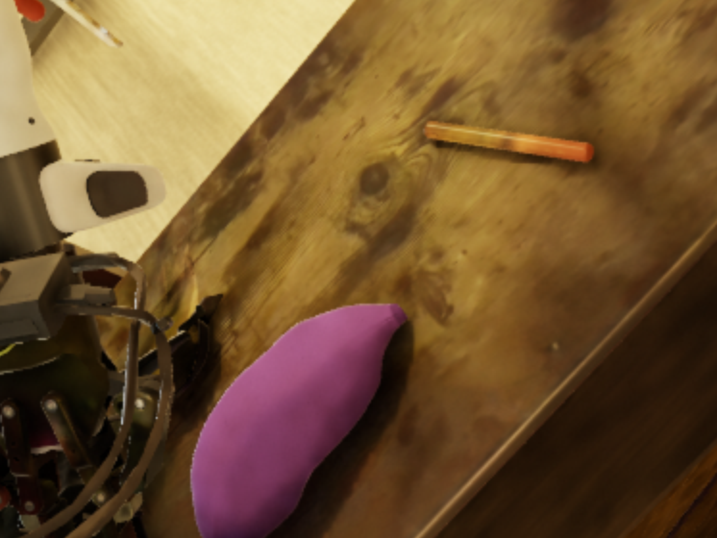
The straight-line distance between point (x=445, y=406) and the purple toy at (x=266, y=471) is thirteen centimetres.
The z-distance from the camera to the red-orange marker at (x=506, y=143) is seventy-four centimetres.
The distance from the camera to the purple toy at (x=266, y=471) is seventy-two centimetres.
Along the camera's viewing axis, point (x=629, y=394) is ninety-seven centimetres out.
By my estimate, point (x=0, y=95) is fifty-two centimetres from the camera.
Relative to point (x=10, y=279), point (x=614, y=421) is further back by forty-nine centimetres.
The estimated depth of point (x=525, y=389) from the camera is sixty-nine centimetres.
The range from the camera to point (x=327, y=533) is seventy-three centimetres.
